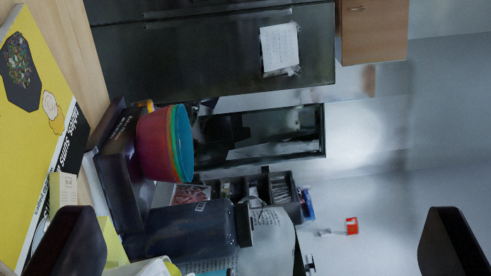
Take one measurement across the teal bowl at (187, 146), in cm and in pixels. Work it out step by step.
Real span ~ 12.5 cm
Edges: (179, 104), (188, 181)
Span in the image = sqrt((188 - 179)**2 + (181 - 104)**2) = 78 px
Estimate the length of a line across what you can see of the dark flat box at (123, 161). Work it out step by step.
Real span ~ 17.7 cm
Edges: (118, 117), (133, 232)
Span in the image = sqrt((133 - 118)**2 + (232 - 117)**2) = 116 px
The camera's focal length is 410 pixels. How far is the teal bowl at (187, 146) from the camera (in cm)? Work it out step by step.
Distance = focal length * real span / span in the image = 410 * 12.5 / 78 = 65.7 cm
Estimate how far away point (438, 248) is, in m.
0.099
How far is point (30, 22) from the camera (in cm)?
43.6
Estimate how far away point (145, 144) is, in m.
0.593
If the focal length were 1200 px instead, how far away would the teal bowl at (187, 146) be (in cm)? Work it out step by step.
Distance = focal length * real span / span in the image = 1200 * 12.5 / 78 = 192.3 cm
